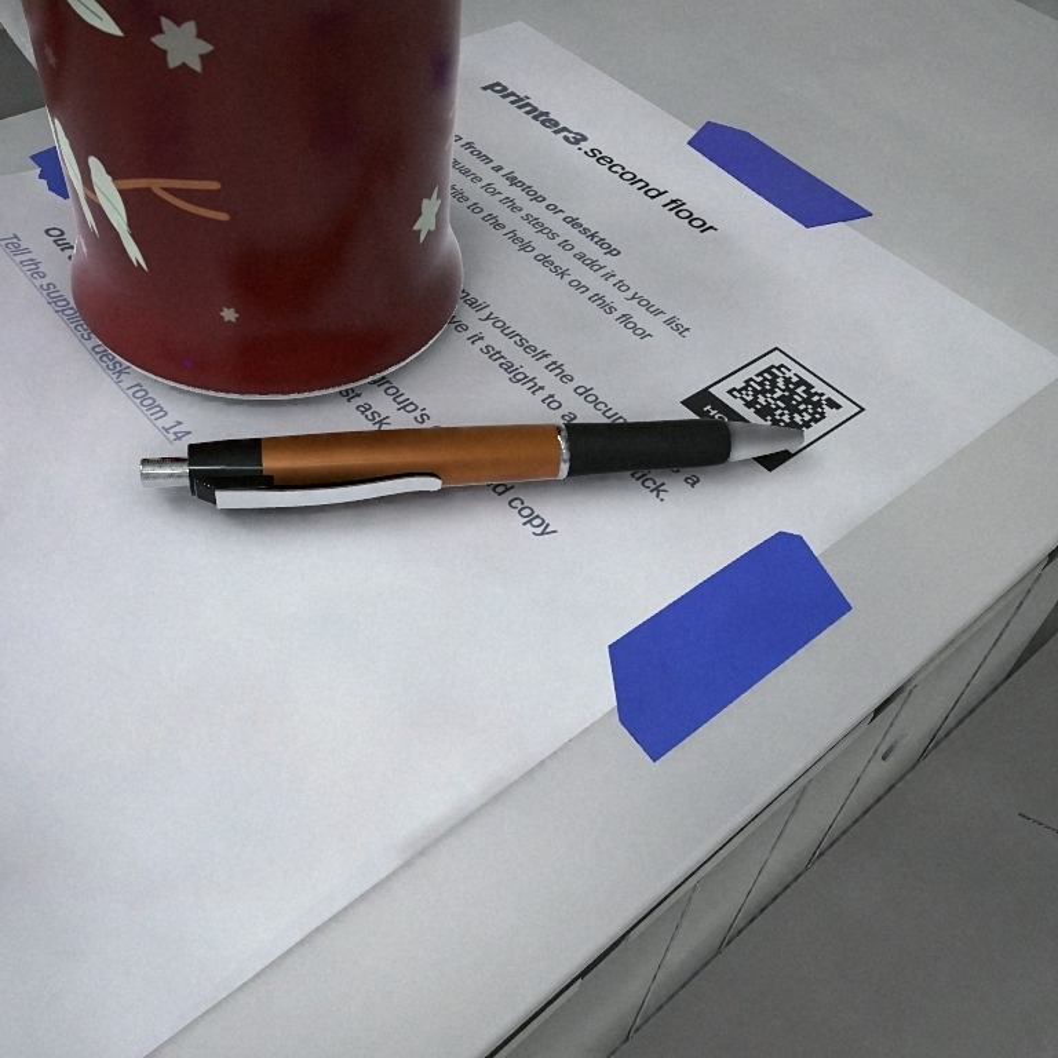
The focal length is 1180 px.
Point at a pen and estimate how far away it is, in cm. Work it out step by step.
Pixel: (413, 458)
Opposite edges: (140, 481), (804, 434)
Span in the image = sqrt((804 - 140)**2 + (481 - 434)**2) = 666 px
Physical span ~ 14.0 cm
Depth = focal length * physical span / span in the image = 1180 * 14.0 / 666 = 24.8 cm
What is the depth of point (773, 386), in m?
0.28
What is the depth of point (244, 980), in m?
0.18
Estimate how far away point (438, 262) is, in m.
0.27
